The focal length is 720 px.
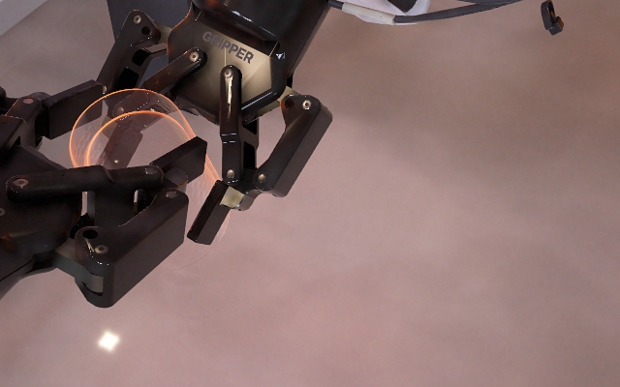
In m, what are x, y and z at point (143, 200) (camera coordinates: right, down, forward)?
(-0.077, 0.003, 0.332)

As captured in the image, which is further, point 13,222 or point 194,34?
point 194,34

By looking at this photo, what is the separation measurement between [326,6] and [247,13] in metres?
0.05

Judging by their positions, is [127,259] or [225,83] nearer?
[127,259]

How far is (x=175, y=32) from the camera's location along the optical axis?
0.43 metres

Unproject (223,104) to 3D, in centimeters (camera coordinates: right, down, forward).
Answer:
(-4.9, -5.1, 40.6)

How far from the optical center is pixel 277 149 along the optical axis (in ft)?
1.30

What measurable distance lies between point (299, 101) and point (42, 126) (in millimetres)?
136

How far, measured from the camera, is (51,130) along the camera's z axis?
37.2 cm

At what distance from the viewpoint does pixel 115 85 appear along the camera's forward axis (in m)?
0.43

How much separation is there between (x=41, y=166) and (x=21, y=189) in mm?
27

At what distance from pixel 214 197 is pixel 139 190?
7.6 cm

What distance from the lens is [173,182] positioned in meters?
0.34

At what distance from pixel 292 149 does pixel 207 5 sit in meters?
0.09

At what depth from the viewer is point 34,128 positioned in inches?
14.02

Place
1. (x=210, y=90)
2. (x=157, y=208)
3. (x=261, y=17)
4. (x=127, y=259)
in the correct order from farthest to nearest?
1. (x=210, y=90)
2. (x=261, y=17)
3. (x=157, y=208)
4. (x=127, y=259)

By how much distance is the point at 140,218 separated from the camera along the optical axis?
305mm

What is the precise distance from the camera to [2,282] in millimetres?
282

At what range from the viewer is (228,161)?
40.4cm

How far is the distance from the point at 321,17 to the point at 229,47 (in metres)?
0.06

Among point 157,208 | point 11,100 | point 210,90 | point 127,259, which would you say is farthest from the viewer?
point 210,90

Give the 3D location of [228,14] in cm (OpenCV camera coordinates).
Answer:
(-4.5, -9.9, 39.3)

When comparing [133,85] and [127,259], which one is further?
[133,85]
